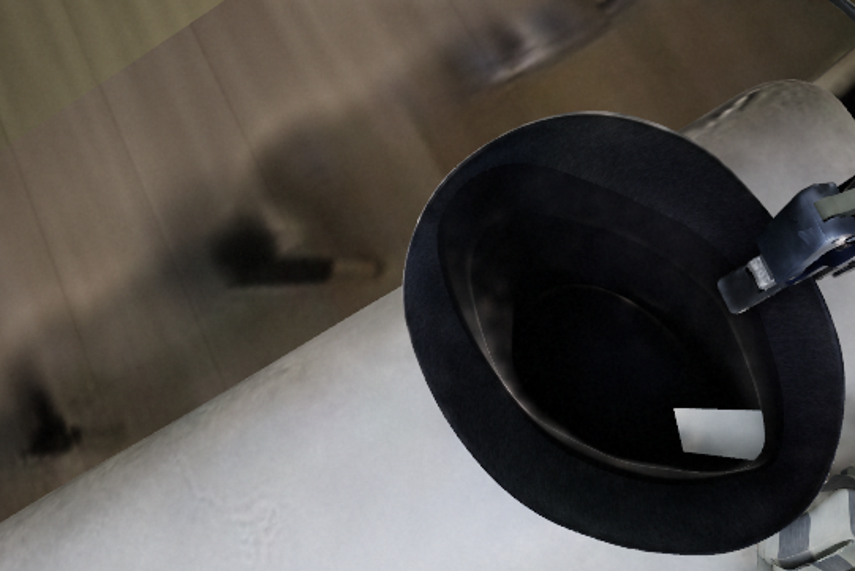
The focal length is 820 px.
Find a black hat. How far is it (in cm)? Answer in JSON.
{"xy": [601, 268], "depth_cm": 54.6}
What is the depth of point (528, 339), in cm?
55.0
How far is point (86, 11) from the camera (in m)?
1.415
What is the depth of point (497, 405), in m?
0.449
